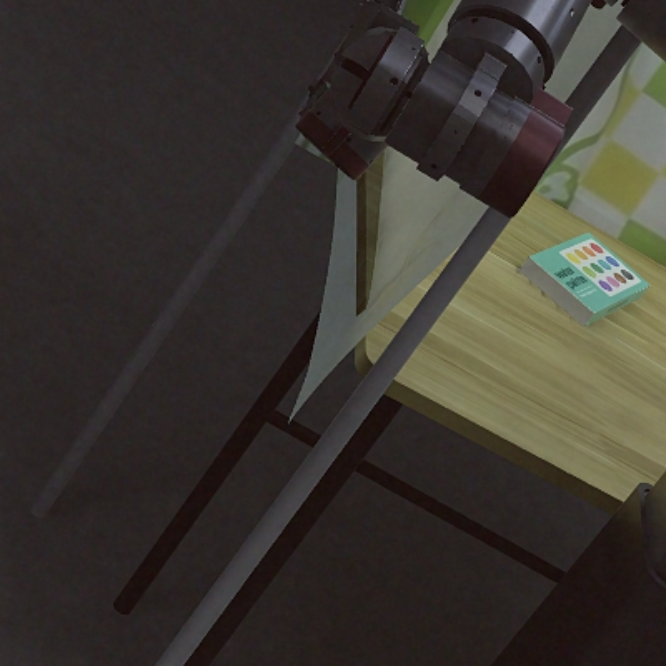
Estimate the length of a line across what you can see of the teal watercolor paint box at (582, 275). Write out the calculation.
True span ≈ 9.8 cm
Endpoints: (550, 248), (619, 307)
Span in pixels = sqrt((619 - 550)^2 + (307 - 248)^2) = 91 px
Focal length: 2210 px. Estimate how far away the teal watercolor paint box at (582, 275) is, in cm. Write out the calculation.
Distance from the camera = focal length * true span / span in pixels = 2210 * 9.8 / 91 = 238.0 cm
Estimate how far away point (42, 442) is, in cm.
294.0
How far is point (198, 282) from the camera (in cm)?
265.2
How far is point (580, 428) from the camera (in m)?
2.121
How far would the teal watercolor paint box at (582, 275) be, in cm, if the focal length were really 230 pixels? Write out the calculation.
Distance from the camera = focal length * true span / span in pixels = 230 * 9.8 / 91 = 24.8 cm
